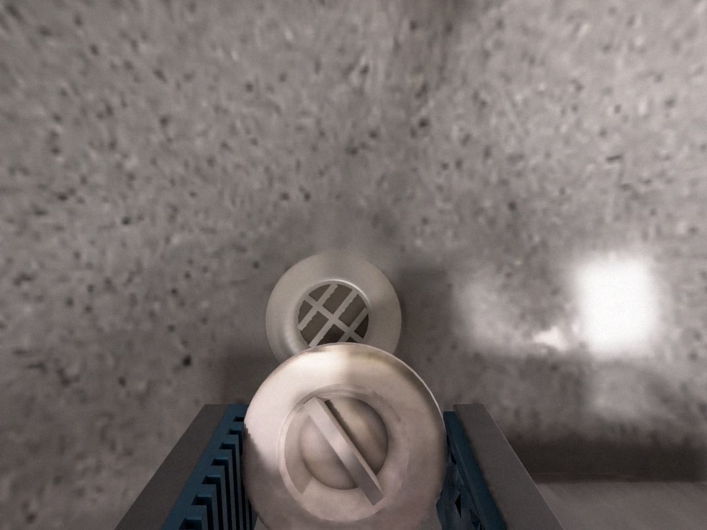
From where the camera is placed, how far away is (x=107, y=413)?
174 mm

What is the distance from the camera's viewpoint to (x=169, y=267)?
0.185m

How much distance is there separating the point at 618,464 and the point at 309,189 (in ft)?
0.540

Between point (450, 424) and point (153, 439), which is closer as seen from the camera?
point (450, 424)

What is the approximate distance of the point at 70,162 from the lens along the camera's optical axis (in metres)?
0.166

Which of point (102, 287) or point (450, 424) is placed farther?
point (102, 287)

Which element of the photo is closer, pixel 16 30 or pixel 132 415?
pixel 16 30

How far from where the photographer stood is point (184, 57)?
0.169m

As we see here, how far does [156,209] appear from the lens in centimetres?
18.1

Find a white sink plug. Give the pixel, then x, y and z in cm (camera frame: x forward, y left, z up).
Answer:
(314, 442), at (8.1, 0.7, -3.2)

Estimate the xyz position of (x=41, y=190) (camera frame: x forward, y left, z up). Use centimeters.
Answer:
(16.4, 11.4, 2.7)

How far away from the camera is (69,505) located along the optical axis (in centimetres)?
16.3

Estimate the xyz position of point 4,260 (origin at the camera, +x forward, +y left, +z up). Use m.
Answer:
(0.161, 0.126, 0.002)

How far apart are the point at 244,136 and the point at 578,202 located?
0.455ft

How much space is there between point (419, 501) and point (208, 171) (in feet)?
0.500

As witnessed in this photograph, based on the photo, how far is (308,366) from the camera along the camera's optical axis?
7.7 centimetres

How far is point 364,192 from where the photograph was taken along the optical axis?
0.193 m

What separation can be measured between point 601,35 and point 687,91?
0.118 ft
